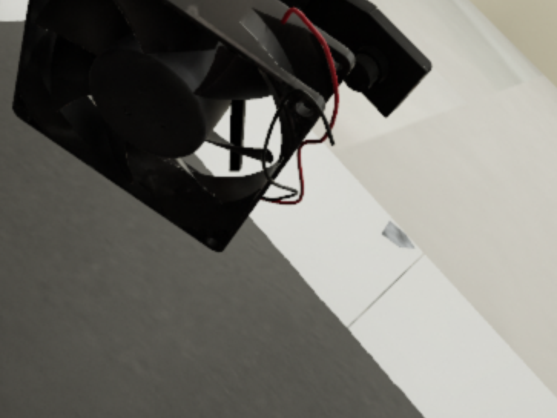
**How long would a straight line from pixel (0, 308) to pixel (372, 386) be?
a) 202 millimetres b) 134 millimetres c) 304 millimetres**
c) 304 millimetres

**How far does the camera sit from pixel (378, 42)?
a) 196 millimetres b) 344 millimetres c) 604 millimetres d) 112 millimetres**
b) 344 millimetres

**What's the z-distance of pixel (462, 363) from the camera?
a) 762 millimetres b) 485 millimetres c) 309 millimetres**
a) 762 millimetres

